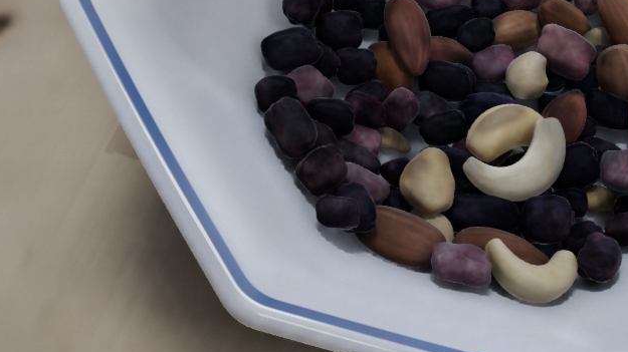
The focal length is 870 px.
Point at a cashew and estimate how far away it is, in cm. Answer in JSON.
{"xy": [540, 168], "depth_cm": 18.9}
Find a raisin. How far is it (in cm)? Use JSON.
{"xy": [539, 225], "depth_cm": 18.8}
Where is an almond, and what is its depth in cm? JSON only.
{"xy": [402, 19], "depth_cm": 20.3}
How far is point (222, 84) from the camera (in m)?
0.18
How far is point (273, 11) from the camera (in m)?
0.20
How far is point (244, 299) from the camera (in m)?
0.13
